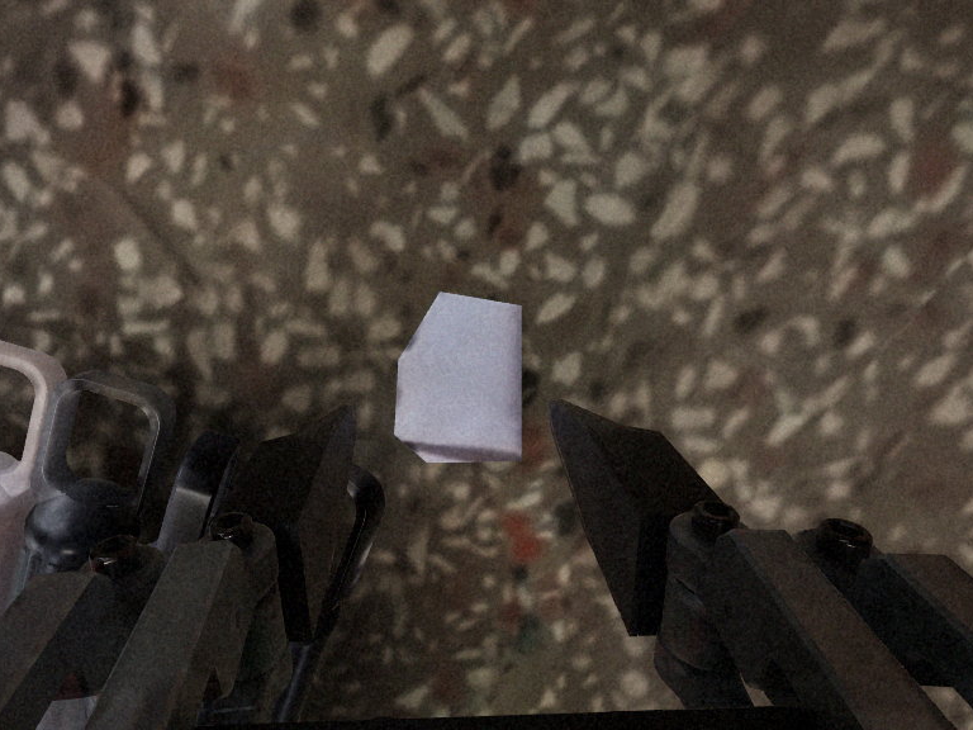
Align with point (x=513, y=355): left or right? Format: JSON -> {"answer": "right"}
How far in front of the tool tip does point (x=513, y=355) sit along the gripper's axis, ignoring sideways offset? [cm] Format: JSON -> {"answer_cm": 2}
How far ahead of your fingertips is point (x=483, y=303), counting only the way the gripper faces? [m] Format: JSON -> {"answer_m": 0.02}
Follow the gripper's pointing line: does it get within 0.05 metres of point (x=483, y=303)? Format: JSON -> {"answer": true}
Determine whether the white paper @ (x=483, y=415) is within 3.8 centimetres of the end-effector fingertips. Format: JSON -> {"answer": true}
